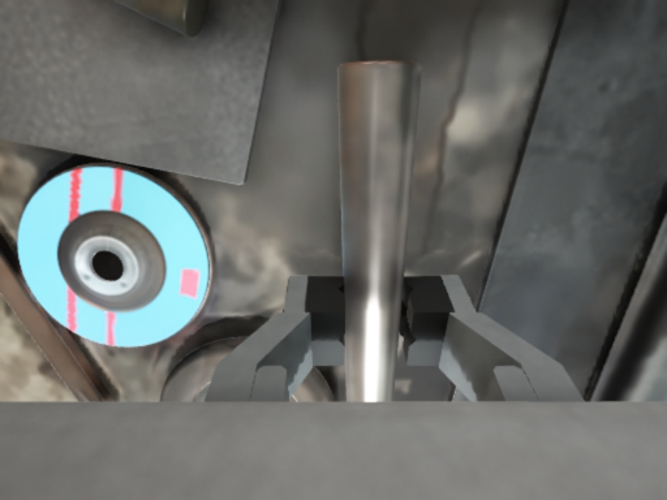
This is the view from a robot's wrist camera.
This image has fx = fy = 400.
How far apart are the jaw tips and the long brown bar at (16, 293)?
17.1 cm
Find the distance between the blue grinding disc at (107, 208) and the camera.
17.0 cm
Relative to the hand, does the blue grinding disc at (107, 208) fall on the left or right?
Left
